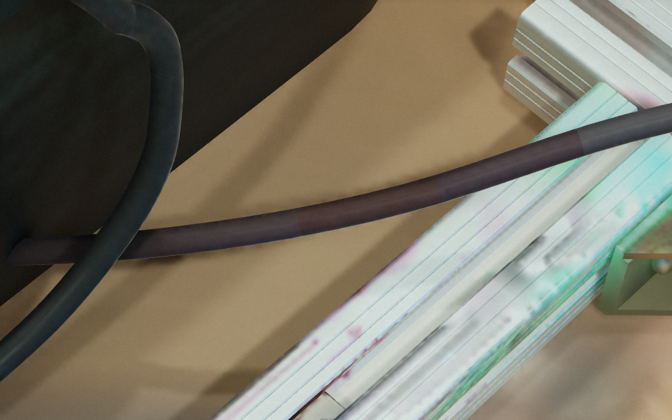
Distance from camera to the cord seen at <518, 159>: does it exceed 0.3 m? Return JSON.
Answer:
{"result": true}
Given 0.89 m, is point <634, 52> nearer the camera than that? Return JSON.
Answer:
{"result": true}
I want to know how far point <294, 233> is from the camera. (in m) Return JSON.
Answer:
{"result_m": 0.611}
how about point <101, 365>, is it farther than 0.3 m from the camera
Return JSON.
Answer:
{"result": true}
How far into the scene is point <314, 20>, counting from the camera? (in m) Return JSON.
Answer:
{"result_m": 0.693}
